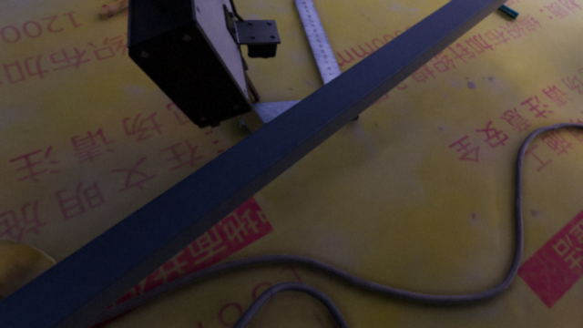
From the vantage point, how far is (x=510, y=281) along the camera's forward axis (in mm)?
330

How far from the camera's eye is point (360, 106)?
0.301 metres

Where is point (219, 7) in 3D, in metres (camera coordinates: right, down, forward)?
(-0.053, -0.115, 0.263)

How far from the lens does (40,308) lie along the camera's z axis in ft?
0.612

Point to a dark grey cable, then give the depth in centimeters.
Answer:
(308, 290), 28.7 centimeters

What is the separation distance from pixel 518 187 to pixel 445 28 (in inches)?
7.45

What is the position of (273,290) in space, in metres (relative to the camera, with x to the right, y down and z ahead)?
(-0.013, 0.095, 0.268)

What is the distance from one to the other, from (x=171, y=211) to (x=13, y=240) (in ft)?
0.395

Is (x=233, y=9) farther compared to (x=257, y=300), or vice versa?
(x=233, y=9)

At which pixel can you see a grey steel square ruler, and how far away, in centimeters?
(316, 35), 47.2 centimeters

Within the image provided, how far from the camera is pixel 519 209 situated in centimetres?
37.4

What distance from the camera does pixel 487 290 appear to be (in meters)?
0.325

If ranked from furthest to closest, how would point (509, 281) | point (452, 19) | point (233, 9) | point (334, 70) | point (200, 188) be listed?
point (334, 70), point (452, 19), point (509, 281), point (233, 9), point (200, 188)

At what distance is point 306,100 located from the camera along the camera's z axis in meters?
0.281

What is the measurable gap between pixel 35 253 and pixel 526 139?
1.642ft

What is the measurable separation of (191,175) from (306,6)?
36.1 centimetres

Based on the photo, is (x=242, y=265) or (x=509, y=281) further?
(x=509, y=281)

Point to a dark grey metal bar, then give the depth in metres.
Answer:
[166, 224], 0.217 metres

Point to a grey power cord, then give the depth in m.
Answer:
(117, 311), 0.269 m

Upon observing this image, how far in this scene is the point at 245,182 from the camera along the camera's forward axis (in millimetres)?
239

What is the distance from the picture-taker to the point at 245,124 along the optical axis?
14.10 inches
